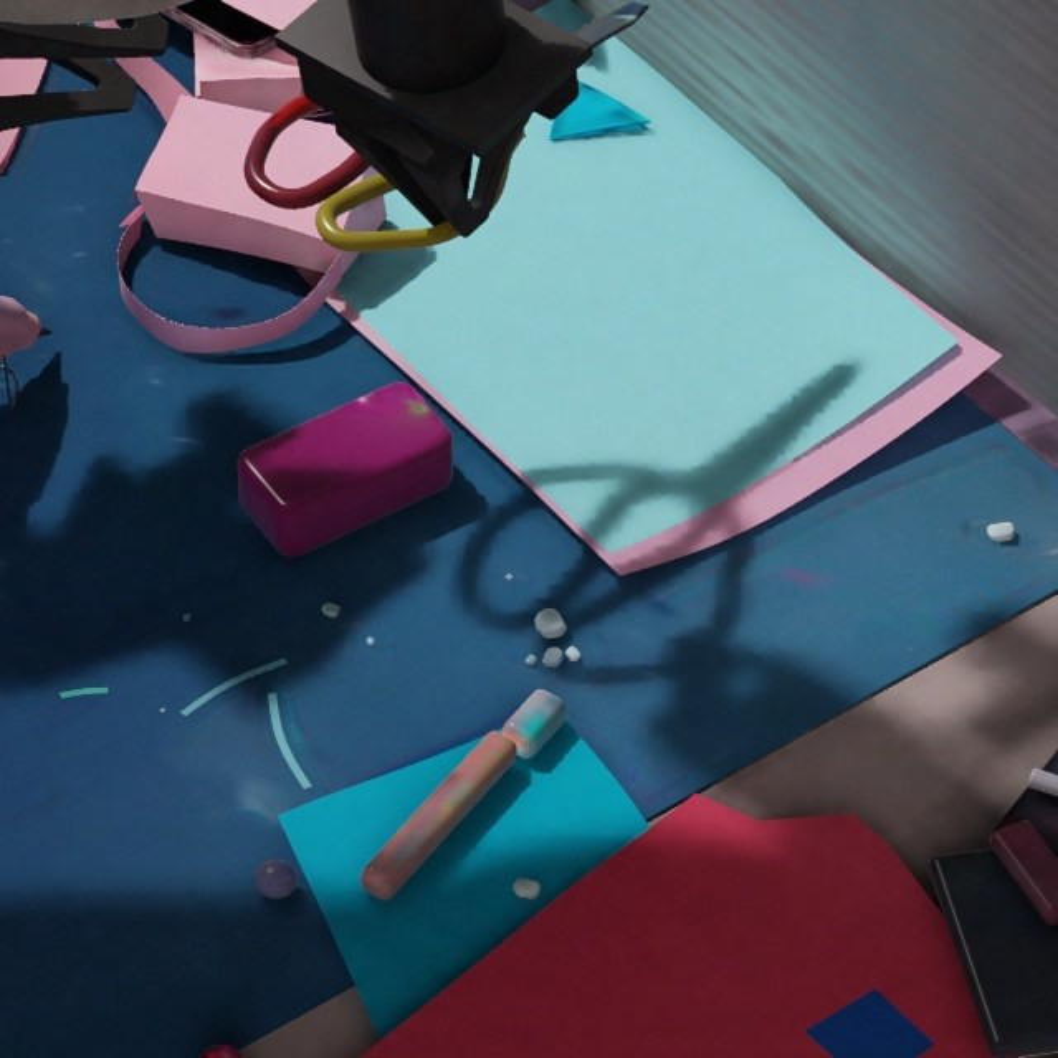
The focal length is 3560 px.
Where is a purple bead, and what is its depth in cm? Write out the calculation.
Position in the image: (270, 878)
Endpoints: (256, 878), (297, 878)
Apparent size = 297 − 256 = 41 px
Real size ≈ 1.5 cm
Distance = focal length × real size ÷ apparent size = 3560 × 1.5 ÷ 41 = 130.2 cm
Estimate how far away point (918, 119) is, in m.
1.560
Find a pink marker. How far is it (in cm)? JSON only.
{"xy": [420, 829], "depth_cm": 136.7}
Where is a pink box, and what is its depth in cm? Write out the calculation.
Position in the image: (212, 204)
Endpoints: (135, 188), (335, 286)
Apparent size = √((335 − 135)² + (286 − 188)²) = 223 px
Real size ≈ 10.6 cm
Distance = focal length × real size ÷ apparent size = 3560 × 10.6 ÷ 223 = 169.2 cm
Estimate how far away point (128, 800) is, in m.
1.396
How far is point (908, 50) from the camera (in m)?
1.545
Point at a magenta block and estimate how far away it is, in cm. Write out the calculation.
Position in the image: (334, 500)
Endpoints: (247, 513), (444, 424)
Apparent size = √((444 − 247)² + (513 − 424)²) = 216 px
Real size ≈ 9.2 cm
Distance = focal length × real size ÷ apparent size = 3560 × 9.2 ÷ 216 = 151.6 cm
